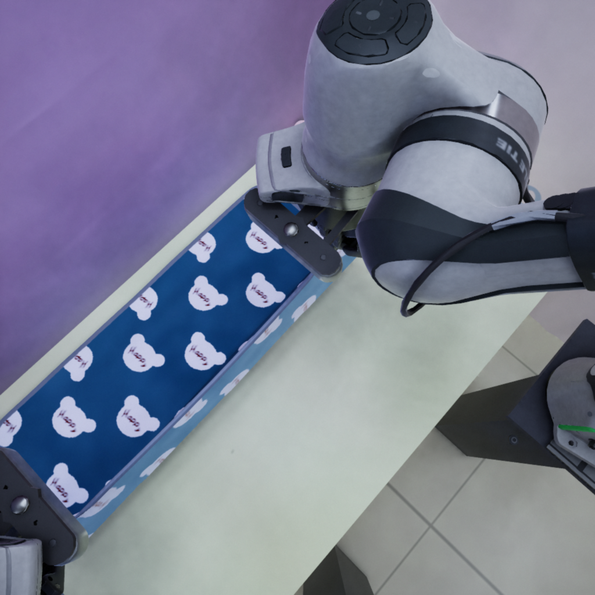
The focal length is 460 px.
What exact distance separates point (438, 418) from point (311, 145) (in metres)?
0.554

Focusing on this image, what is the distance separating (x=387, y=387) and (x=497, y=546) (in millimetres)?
949

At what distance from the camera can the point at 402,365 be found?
79.0cm

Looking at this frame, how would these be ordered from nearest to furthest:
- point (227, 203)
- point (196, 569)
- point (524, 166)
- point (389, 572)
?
point (524, 166), point (196, 569), point (227, 203), point (389, 572)

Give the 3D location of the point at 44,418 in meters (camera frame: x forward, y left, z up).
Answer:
(0.771, 0.429, -0.205)

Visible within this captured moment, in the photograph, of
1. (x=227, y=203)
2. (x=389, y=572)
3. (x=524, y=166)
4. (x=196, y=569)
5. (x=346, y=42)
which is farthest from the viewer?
(x=389, y=572)

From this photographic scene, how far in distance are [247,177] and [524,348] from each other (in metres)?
1.151

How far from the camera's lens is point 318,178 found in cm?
39.9

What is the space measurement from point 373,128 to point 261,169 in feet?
0.455

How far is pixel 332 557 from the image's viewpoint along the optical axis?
4.120ft

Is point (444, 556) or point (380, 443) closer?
point (380, 443)

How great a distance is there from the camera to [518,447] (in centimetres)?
100.3

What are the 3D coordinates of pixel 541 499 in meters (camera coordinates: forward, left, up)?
(1.403, -0.751, -0.624)

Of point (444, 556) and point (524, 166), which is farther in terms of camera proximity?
point (444, 556)

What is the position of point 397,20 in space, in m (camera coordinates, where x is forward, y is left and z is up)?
(0.273, -0.060, 0.167)

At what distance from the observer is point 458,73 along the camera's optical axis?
28.6cm

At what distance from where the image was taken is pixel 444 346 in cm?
79.8

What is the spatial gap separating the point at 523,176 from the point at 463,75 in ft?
0.251

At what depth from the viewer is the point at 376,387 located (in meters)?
0.780

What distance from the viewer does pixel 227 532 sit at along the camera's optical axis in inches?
28.35

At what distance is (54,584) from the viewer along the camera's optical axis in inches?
17.26

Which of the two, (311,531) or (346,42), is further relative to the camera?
(311,531)

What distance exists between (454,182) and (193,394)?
2.004 ft
